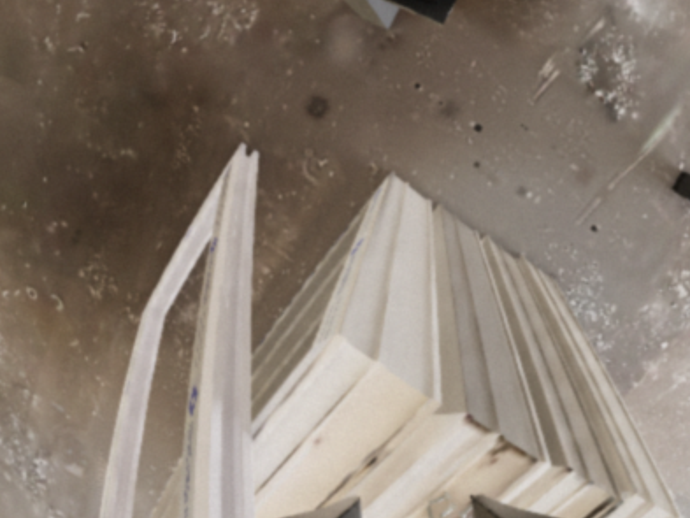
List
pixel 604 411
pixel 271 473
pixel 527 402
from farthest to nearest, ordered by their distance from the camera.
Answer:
1. pixel 604 411
2. pixel 527 402
3. pixel 271 473

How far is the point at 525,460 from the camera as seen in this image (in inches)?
13.94

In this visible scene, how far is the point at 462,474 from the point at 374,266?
207 millimetres

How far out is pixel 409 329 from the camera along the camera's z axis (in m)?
0.422

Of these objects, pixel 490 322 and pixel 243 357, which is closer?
pixel 243 357

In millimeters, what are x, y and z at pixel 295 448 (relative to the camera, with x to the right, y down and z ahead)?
(-39, 142, 378)

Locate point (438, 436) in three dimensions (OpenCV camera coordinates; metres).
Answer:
(0.066, 0.128, 0.358)

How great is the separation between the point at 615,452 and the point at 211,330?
0.388m

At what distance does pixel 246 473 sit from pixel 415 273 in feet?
0.922

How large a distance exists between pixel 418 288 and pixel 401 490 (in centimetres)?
20.5

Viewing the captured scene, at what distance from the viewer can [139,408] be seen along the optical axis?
2.619 ft

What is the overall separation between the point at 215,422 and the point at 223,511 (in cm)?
7.0

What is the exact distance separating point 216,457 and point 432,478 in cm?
16.3

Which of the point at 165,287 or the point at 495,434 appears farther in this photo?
the point at 165,287

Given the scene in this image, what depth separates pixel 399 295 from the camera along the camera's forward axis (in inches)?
18.34

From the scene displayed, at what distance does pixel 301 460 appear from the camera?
383 millimetres

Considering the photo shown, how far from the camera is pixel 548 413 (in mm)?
419

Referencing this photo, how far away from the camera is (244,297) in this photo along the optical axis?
0.530 metres

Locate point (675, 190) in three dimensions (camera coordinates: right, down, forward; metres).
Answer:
(0.589, -0.138, 0.812)

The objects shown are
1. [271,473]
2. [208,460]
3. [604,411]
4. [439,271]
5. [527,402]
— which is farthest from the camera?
[439,271]

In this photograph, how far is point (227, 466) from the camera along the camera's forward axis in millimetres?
358

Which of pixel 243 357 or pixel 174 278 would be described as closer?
pixel 243 357

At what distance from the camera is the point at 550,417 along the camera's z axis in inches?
16.28
